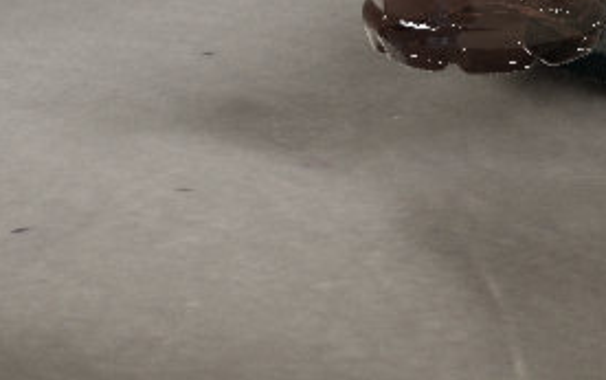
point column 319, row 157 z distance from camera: 1205 millimetres
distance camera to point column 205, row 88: 1282 millimetres
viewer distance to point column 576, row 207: 1147 millimetres
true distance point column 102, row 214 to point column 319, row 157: 73 millimetres
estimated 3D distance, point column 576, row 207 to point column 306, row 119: 121 millimetres
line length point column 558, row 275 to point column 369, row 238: 60 millimetres
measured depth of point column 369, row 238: 1128 millimetres
